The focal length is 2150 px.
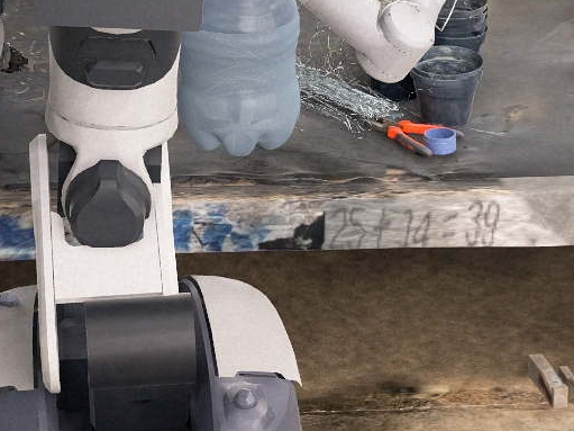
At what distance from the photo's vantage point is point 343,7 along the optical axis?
3.560 m

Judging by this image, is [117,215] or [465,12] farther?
[465,12]

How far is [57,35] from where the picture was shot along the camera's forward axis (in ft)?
11.782

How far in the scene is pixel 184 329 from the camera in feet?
11.555

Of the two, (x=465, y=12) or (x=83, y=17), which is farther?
(x=465, y=12)

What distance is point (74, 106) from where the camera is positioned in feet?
11.964

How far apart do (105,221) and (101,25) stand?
13.93 inches

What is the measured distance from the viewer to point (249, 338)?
378.7 cm

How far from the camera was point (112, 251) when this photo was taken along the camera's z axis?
3634 millimetres

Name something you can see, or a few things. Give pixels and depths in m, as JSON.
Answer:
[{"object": "orange pliers", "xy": [416, 147], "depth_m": 4.168}]

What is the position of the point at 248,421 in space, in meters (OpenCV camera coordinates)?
(-0.063, 0.339, 3.541)

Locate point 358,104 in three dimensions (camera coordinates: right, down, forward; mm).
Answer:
(144, -223, 4310)

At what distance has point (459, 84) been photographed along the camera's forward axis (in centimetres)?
421.5

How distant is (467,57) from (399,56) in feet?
2.534

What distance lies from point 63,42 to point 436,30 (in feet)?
3.561

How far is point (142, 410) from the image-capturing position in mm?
3757

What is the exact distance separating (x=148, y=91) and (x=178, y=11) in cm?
22.9
